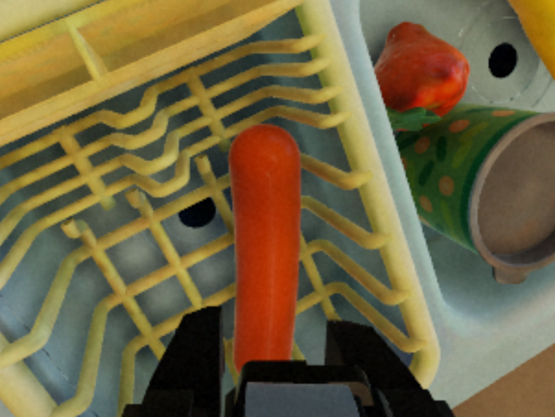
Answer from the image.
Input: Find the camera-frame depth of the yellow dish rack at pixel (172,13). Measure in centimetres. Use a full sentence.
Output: The distance from the camera to the yellow dish rack at pixel (172,13) is 11.9 cm.
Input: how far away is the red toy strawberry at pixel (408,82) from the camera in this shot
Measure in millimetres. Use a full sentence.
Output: From the viewpoint of this photo, the red toy strawberry at pixel (408,82) is 155 mm away.
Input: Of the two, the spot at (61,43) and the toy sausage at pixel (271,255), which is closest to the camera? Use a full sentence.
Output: Of the toy sausage at pixel (271,255) and the spot at (61,43), the one nearer the lens is the spot at (61,43).
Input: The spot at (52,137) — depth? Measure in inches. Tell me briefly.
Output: The spot at (52,137) is at a depth of 5.3 in.
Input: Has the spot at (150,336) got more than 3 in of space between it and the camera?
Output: yes
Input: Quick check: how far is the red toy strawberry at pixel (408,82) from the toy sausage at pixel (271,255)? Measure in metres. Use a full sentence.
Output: Between the red toy strawberry at pixel (408,82) and the toy sausage at pixel (271,255), the distance is 0.081 m.
